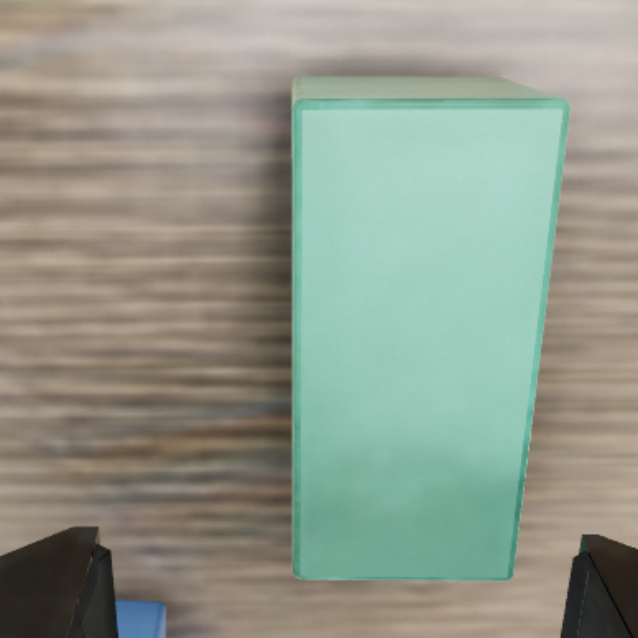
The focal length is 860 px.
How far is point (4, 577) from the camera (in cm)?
8.7
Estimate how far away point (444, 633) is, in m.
0.150
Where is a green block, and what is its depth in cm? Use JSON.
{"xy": [451, 232], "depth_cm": 9.3}
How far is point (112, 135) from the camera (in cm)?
11.9
